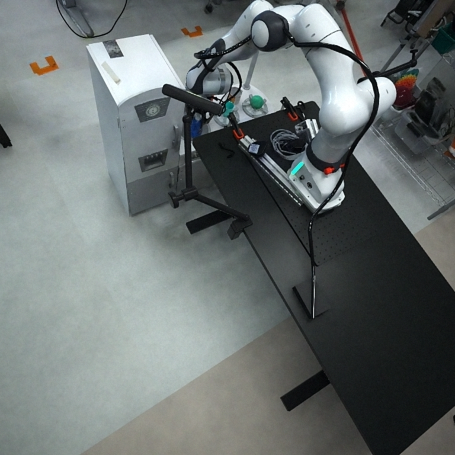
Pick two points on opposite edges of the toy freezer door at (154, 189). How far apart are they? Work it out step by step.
Physical span ≈ 25.0 cm
Opposite edges: (128, 199), (175, 182)
Apparent span = √((175 - 128)² + (199 - 182)²) = 50 px
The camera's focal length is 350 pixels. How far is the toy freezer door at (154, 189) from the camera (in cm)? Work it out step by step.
Depth = focal length × physical span / apparent span = 350 × 25.0 / 50 = 175.0 cm
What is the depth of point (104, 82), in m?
1.204
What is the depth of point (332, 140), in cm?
105.3
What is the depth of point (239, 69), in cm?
252.2
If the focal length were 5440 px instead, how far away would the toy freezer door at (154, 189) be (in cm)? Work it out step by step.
Depth = focal length × physical span / apparent span = 5440 × 25.0 / 50 = 2720.0 cm
